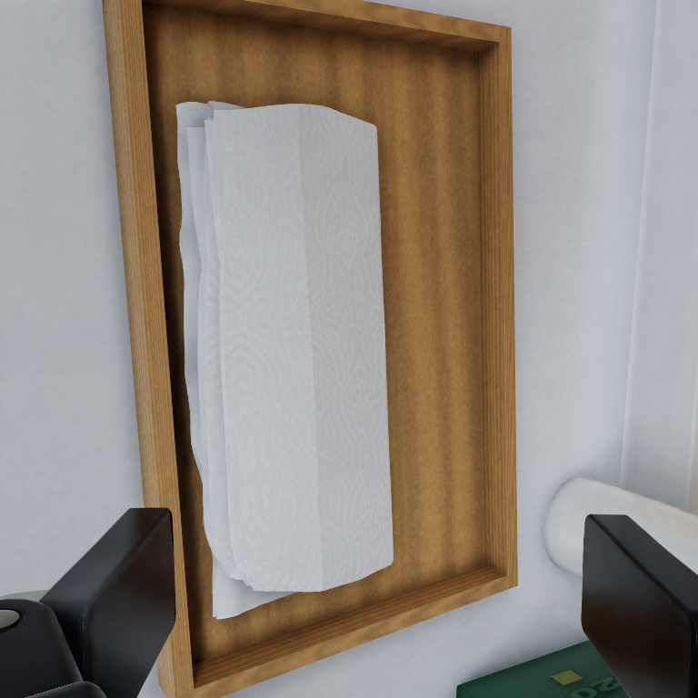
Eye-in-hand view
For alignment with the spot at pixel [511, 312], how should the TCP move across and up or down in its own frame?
7.9 centimetres right, 2.9 centimetres up
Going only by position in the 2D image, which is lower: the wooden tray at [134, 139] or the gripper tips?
the gripper tips
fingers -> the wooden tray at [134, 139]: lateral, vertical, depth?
8.4 centimetres left, 9.8 centimetres up, 13.7 centimetres forward
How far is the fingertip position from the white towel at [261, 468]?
16.5 centimetres
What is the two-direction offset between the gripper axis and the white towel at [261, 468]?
4.1 centimetres left, 3.1 centimetres down
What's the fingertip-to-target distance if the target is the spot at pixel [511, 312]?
24.9 centimetres
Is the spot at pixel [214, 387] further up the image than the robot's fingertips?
yes
